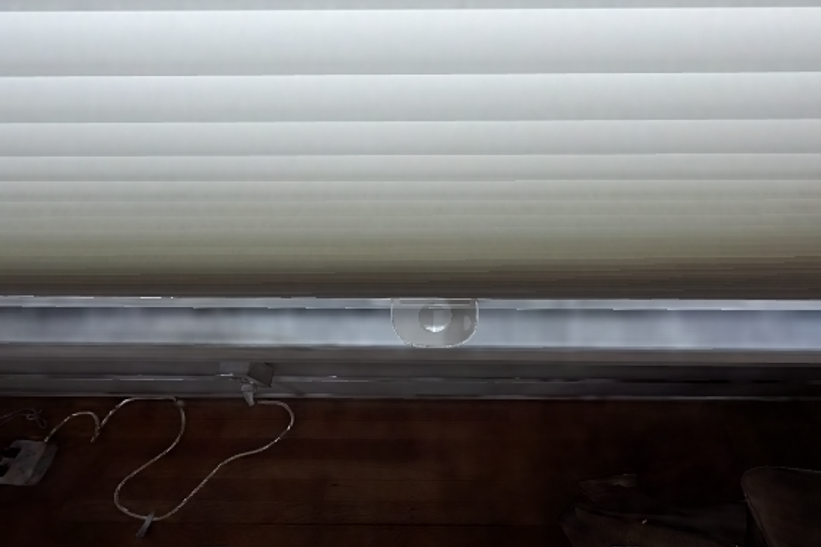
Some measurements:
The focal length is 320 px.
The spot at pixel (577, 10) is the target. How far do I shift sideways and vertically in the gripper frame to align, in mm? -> 39 mm right / 141 mm up
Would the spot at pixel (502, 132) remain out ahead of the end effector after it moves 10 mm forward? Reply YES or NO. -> YES
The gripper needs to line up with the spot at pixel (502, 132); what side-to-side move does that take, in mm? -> 24 mm right
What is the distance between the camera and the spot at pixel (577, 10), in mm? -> ~82 mm
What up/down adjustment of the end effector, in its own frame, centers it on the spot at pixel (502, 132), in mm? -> 120 mm up
